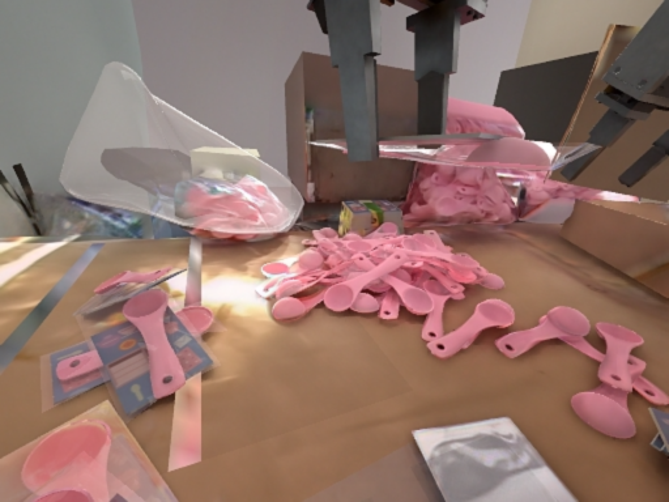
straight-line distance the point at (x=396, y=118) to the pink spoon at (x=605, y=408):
46.8 centimetres
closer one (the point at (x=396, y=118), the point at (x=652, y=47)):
the point at (x=652, y=47)
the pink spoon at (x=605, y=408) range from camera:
21.2 centimetres
